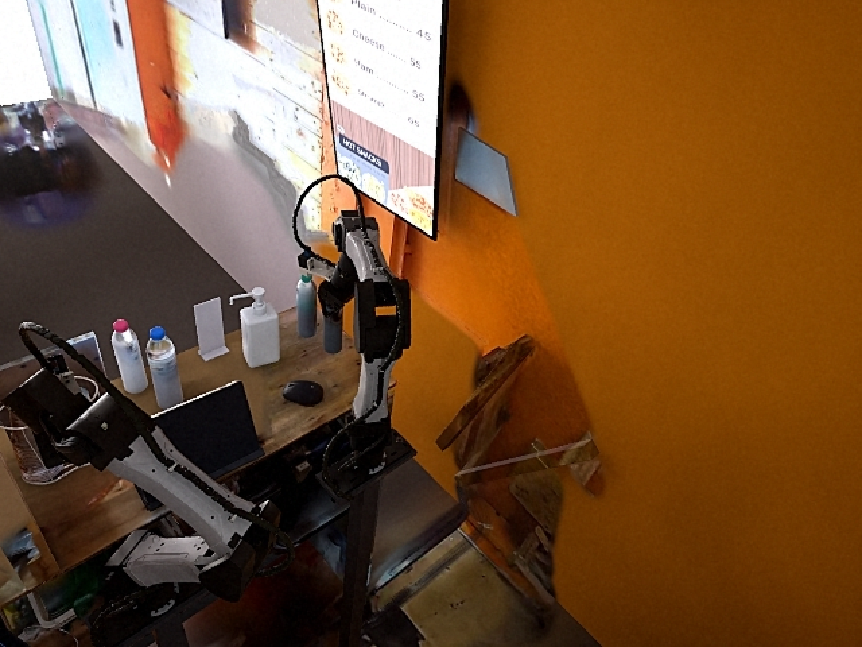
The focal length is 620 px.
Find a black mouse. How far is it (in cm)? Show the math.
Position in the image: (295, 392)
Edges: (283, 389), (324, 394)
Apparent span = √((324 - 283)² + (394 - 389)²) = 41 px
True span ≈ 9.7 cm
Distance from the camera = focal length · true span / apparent span = 620 · 9.7 / 41 = 146.7 cm
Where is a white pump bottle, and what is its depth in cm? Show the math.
Position in the image: (267, 343)
Edges: (242, 336), (278, 334)
Apparent span = √((278 - 242)² + (336 - 334)²) = 36 px
True span ≈ 8.2 cm
Distance from the camera = focal length · true span / apparent span = 620 · 8.2 / 36 = 141.2 cm
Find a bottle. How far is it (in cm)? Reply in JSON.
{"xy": [302, 289], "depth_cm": 150.5}
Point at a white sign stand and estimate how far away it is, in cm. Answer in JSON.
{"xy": [212, 347], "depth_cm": 151.8}
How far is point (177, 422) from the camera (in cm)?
116.4
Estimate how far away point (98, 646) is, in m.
0.959
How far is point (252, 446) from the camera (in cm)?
128.4
